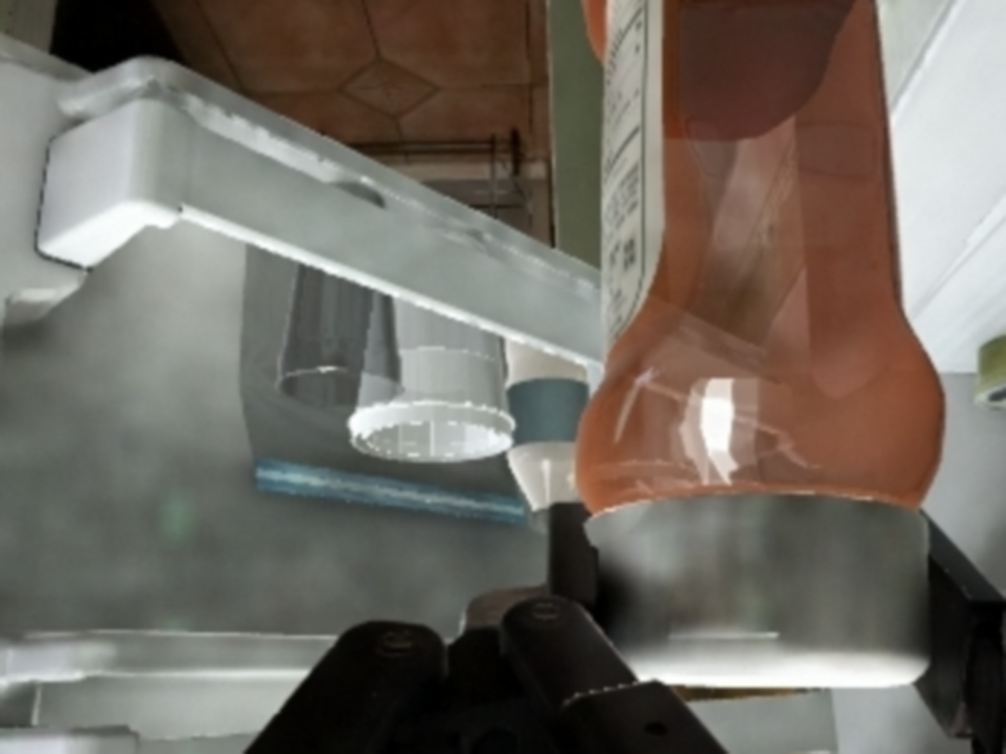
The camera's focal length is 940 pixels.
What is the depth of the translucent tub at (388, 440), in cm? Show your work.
True size ≈ 7.8 cm
Edge pixels: (364, 439), (500, 439)
Apparent size = 500 - 364 = 136 px
Distance = focal length · true size / apparent size = 940 · 7.8 / 136 = 53.9 cm
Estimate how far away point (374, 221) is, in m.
0.458
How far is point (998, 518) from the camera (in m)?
0.883
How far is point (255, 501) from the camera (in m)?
0.512
